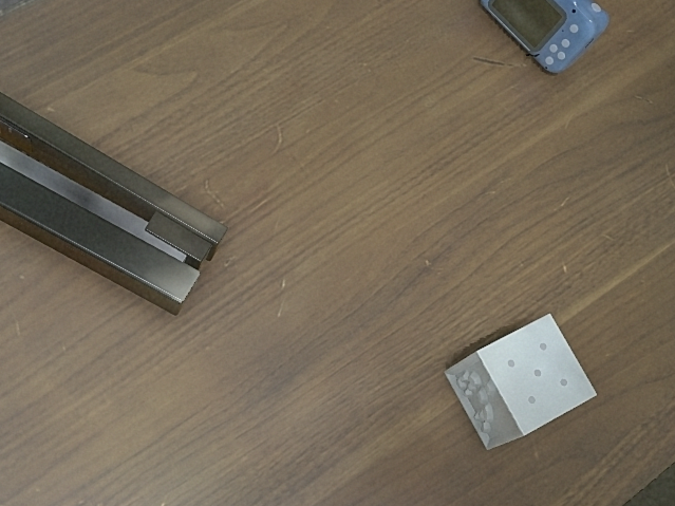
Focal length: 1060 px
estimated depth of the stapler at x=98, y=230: 58 centimeters
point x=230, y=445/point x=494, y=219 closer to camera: point x=230, y=445
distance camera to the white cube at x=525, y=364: 60 centimeters
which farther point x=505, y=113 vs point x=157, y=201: point x=505, y=113
